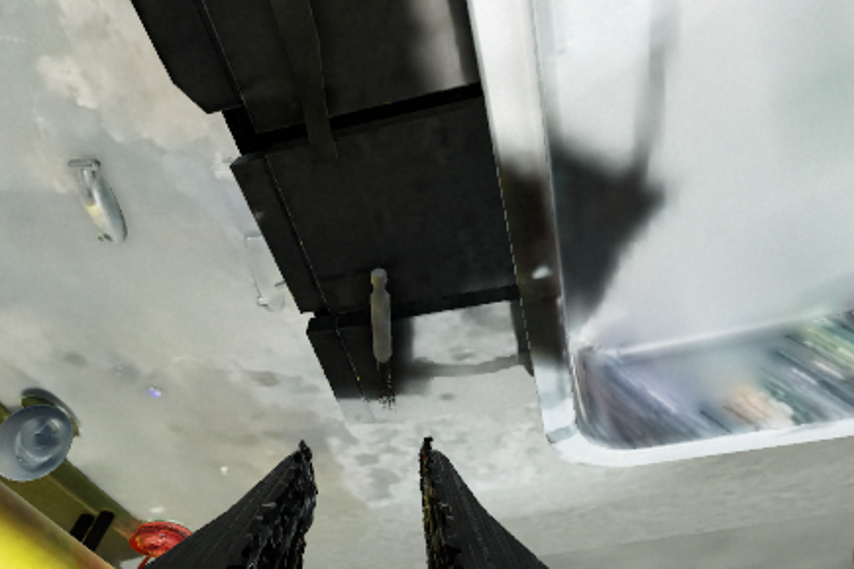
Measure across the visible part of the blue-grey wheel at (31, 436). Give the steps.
Physical span: about 11.1 cm
Edges: (31, 406), (31, 480)
Apparent span = 480 - 406 = 74 px
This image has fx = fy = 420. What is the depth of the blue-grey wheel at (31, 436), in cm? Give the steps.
Distance from the camera = focal length * physical span / apparent span = 420 * 11.1 / 74 = 63.0 cm
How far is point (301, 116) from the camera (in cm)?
14.1
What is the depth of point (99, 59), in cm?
41.6
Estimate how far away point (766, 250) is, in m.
0.16
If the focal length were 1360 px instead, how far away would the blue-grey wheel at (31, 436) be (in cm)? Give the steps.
Distance from the camera = focal length * physical span / apparent span = 1360 * 11.1 / 74 = 204.0 cm
